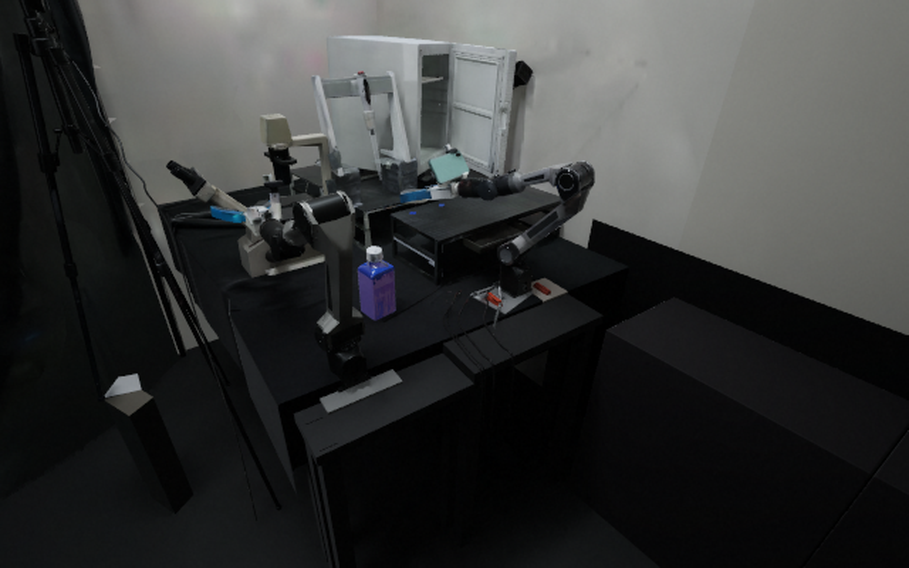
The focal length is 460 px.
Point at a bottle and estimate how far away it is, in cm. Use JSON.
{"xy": [378, 304], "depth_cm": 119.2}
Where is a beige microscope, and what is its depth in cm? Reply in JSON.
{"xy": [280, 138], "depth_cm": 128.1}
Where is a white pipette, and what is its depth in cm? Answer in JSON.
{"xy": [368, 121], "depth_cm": 143.7}
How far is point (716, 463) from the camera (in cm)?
113.6
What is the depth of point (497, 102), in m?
1.578
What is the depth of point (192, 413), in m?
1.867
